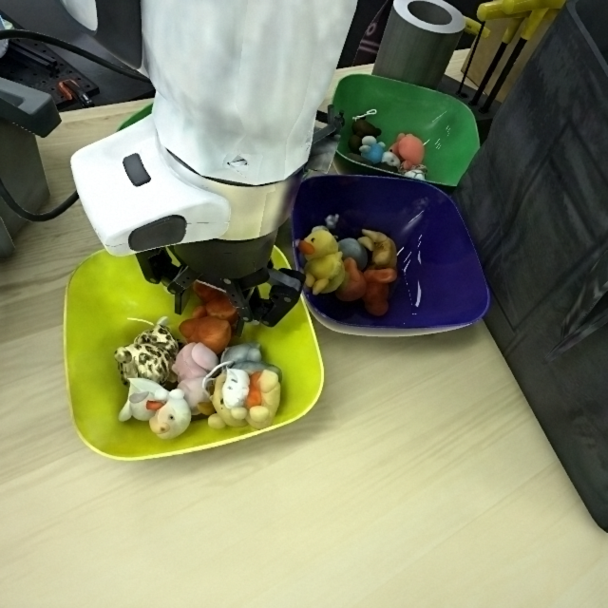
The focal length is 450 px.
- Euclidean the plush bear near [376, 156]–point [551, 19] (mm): 299
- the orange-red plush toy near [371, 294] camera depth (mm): 497
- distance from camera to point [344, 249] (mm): 510
